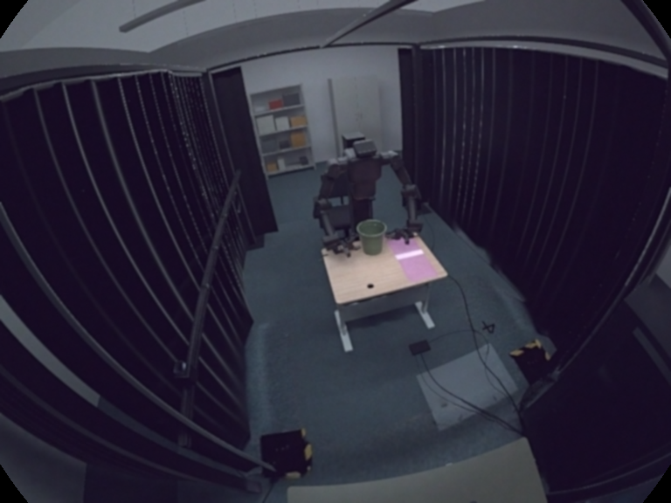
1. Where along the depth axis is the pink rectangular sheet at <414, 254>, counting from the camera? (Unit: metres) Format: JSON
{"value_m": 2.00}
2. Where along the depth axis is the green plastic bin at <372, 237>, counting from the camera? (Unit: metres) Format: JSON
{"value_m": 1.93}
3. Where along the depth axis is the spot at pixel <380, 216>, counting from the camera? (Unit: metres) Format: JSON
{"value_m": 3.69}
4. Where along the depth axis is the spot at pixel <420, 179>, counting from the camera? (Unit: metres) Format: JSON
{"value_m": 3.42}
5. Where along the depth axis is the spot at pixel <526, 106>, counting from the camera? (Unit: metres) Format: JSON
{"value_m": 1.60}
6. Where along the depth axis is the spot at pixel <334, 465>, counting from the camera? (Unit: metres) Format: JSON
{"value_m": 1.39}
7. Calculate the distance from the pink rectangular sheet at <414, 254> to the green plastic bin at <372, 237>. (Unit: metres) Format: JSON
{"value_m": 0.36}
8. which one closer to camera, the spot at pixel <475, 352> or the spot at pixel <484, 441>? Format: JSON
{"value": "spot at pixel <484, 441>"}
